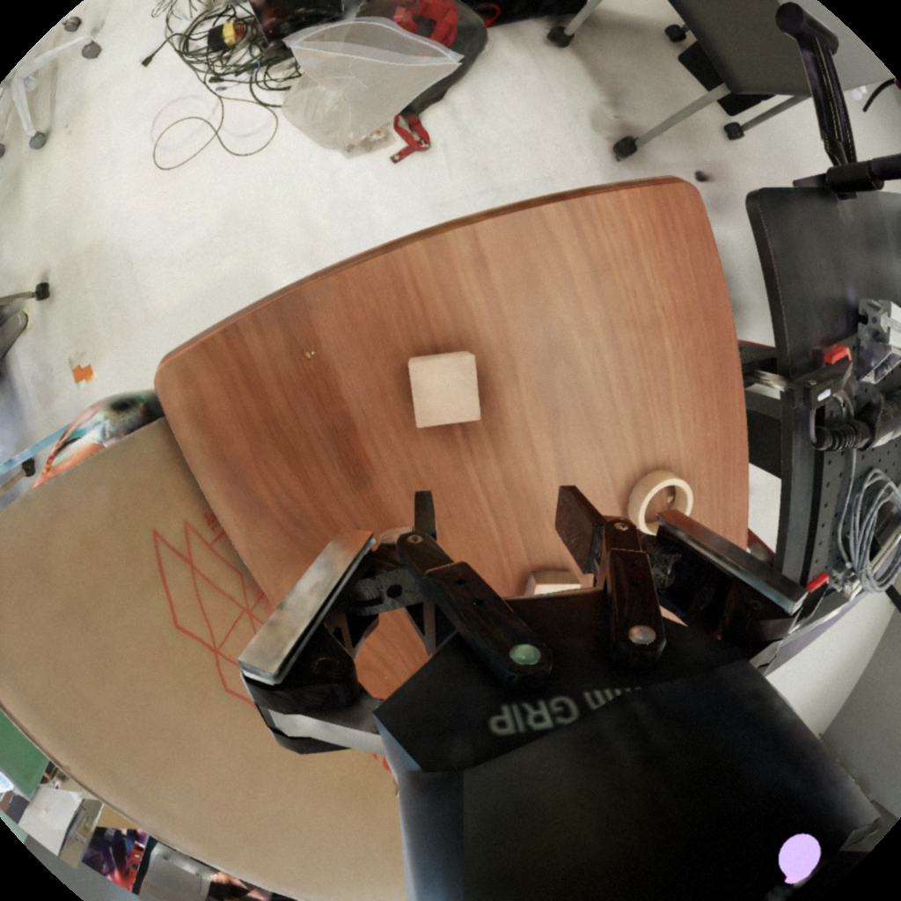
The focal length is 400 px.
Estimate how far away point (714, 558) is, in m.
0.098
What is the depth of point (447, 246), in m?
0.176
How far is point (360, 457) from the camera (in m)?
0.205
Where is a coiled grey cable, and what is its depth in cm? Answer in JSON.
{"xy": [869, 527], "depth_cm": 25.5}
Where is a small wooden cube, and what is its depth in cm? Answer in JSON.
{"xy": [450, 386], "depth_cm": 16.8}
